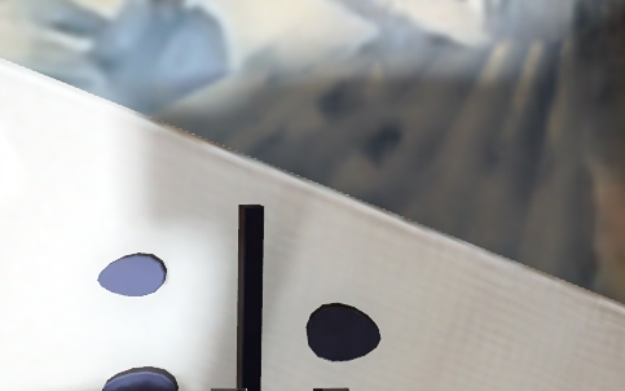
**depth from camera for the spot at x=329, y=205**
It's roughly 16.9 cm from the lens.

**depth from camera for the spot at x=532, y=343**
It's roughly 17.5 cm from the lens.

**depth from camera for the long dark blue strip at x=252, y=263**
It's roughly 16.4 cm from the lens.

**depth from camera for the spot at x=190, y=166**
It's roughly 16.6 cm from the lens.

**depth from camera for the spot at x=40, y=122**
It's roughly 16.4 cm from the lens.

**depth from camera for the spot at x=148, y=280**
It's roughly 16.4 cm from the lens.

